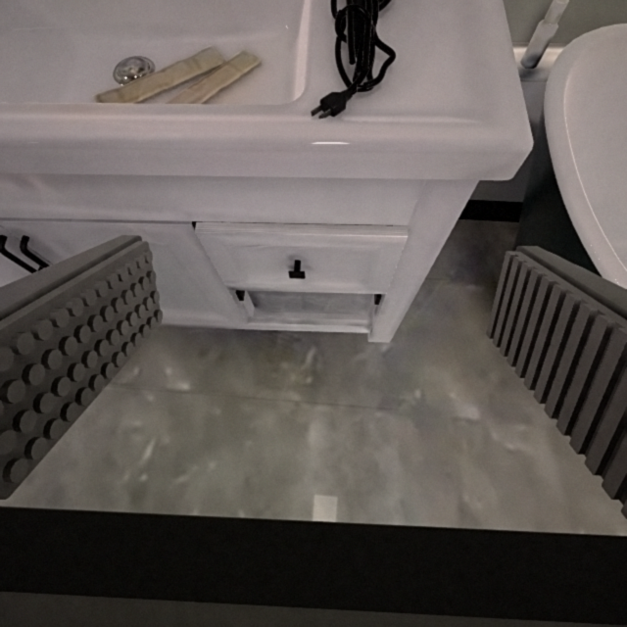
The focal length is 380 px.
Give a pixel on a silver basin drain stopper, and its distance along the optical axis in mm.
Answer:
(129, 67), 605 mm

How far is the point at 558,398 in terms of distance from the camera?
66 millimetres

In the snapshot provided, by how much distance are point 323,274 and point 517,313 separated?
22.61 inches

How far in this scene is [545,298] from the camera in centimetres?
7.1

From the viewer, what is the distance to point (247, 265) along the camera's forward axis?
2.065 feet

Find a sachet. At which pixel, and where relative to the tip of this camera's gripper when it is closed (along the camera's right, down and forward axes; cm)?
[193,96], offset (-18.5, -31.7, 47.3)

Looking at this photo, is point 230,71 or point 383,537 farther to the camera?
point 230,71

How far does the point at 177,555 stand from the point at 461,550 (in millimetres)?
17

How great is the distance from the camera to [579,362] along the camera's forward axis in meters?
0.061

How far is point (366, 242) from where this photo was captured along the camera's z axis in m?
0.541

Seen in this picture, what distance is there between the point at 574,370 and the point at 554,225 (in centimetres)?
54.3

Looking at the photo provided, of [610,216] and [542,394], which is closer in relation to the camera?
[542,394]

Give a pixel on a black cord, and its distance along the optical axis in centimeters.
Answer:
(374, 18), 39.7 centimeters

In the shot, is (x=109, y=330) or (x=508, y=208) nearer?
(x=109, y=330)

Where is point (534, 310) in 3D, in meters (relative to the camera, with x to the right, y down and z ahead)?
(0.043, -0.001, 0.075)

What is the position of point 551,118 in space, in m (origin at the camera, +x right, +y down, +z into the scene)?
(0.305, -0.251, 0.490)

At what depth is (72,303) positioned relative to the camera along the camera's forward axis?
6.2 cm

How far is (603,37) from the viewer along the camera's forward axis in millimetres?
575

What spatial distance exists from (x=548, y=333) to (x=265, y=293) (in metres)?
0.786

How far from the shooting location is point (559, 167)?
1.524 feet
